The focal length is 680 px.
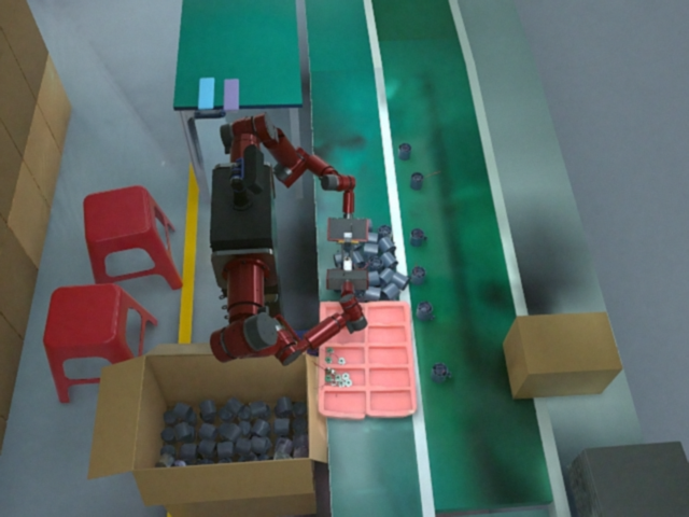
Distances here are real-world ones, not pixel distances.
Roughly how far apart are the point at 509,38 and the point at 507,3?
281mm

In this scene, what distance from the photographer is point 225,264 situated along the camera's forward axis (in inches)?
79.95

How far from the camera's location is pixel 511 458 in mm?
2210

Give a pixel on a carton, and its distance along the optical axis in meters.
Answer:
(585, 344), 2.219 meters

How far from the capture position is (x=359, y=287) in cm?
241.7

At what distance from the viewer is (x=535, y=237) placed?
271.2 centimetres

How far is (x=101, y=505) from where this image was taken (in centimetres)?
277.2

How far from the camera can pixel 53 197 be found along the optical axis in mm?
3664

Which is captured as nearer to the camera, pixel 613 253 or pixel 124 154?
pixel 613 253

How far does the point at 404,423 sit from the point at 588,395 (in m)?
0.644

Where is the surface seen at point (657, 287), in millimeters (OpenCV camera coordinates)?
(1561, 142, 3405)

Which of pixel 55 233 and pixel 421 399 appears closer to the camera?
pixel 421 399

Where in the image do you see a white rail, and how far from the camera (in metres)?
[387,145], 2.972 metres

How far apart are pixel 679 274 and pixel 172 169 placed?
273.4 centimetres

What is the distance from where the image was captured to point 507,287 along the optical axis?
8.462 feet

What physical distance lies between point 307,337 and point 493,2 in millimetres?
2274

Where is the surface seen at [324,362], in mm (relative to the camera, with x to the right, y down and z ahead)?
(-69, 359, 2359)

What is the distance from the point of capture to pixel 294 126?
3.245 m

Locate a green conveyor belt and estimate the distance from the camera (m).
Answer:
(470, 418), 2.284 m

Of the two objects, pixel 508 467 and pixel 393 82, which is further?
pixel 393 82

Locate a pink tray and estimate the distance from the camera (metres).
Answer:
[374,374], 2.356 metres

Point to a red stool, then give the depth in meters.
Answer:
[104,319], 2.783 meters
